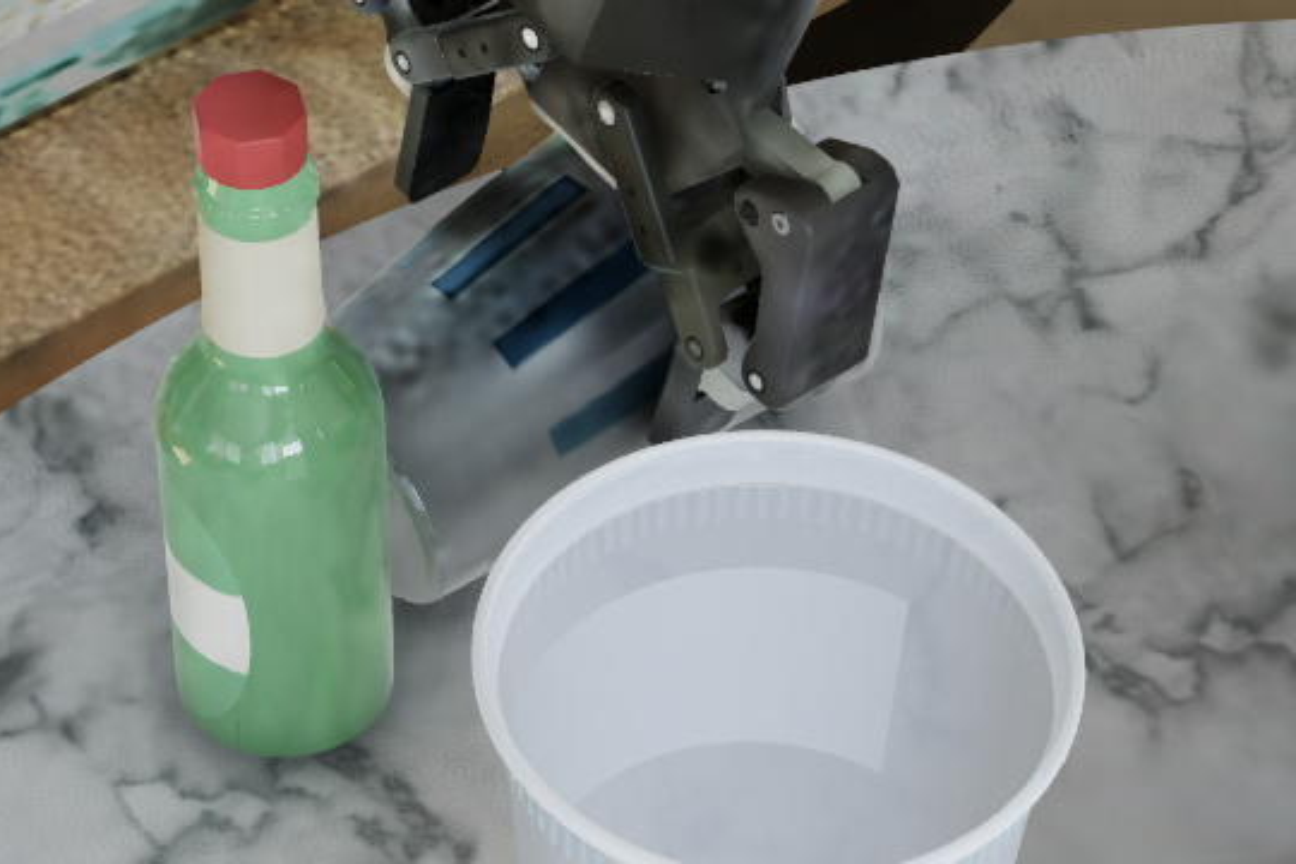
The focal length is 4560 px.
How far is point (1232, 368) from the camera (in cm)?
110.9
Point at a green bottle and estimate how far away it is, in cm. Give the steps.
Location: (241, 514)
Edge pixels: (158, 464), (385, 448)
Size in the image = √((385 − 158)² + (464 − 448)²) = 228 px
Real size ≈ 4.8 cm
Depth = focal length × real size ÷ size in the image = 4560 × 4.8 ÷ 228 = 96.0 cm
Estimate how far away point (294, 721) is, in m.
1.010
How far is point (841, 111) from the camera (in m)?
1.173
